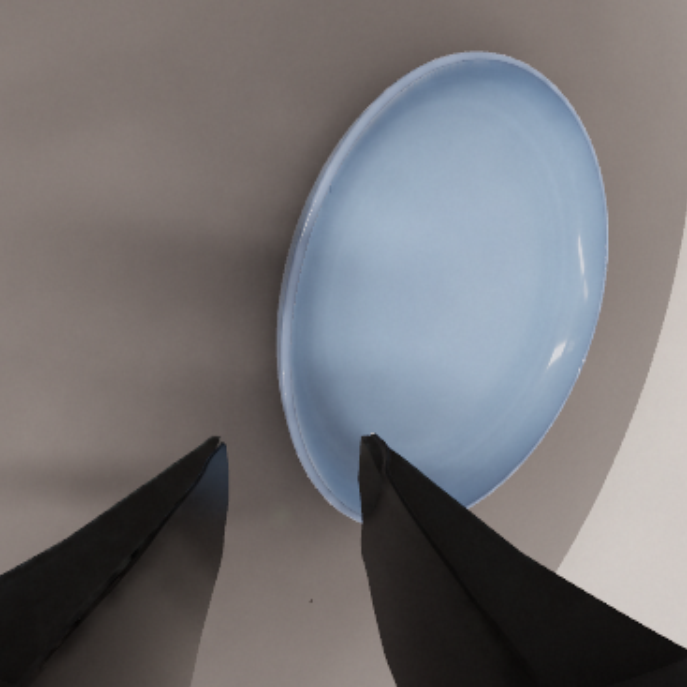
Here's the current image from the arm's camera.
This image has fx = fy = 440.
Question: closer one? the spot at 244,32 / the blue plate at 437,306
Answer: The spot at 244,32.

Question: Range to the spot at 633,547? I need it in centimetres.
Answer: 42.2 centimeters.

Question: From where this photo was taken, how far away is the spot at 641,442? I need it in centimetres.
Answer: 43.8 centimeters.

